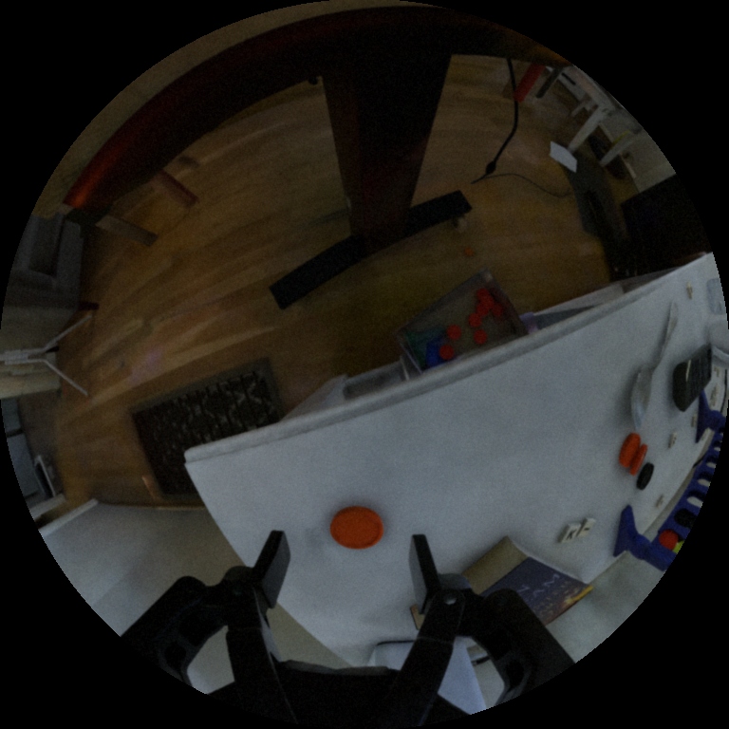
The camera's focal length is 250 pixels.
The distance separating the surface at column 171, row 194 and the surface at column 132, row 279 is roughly 1020 mm.
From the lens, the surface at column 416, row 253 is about 723 mm away.
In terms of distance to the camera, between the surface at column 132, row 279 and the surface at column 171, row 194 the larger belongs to the surface at column 132, row 279.
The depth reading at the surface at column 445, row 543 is 136 mm.
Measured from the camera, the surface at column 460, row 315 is 536 mm away.
